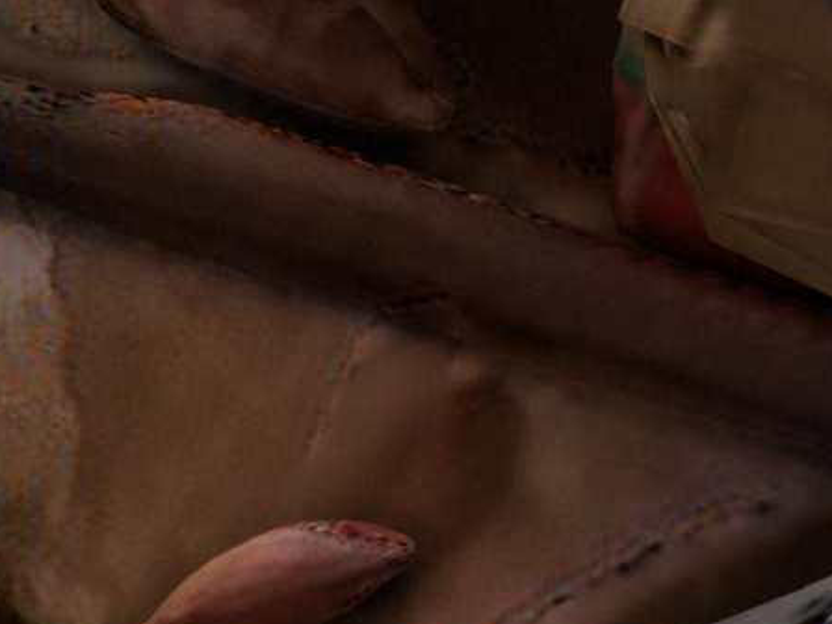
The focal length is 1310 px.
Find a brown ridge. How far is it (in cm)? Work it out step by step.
Location: (164, 171)
Opposite edges: (131, 235), (175, 102)
Span in the image = √((175 - 131)² + (235 - 102)²) = 140 px
Actual span ≈ 4.4 cm
Distance from the camera = focal length × actual span / span in the image = 1310 × 4.4 / 140 = 41.2 cm
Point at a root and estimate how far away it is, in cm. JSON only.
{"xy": [359, 556], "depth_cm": 36.5}
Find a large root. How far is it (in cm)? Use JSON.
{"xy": [270, 45], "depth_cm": 39.8}
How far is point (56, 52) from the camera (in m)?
0.445
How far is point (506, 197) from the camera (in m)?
0.421
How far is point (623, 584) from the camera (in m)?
0.385
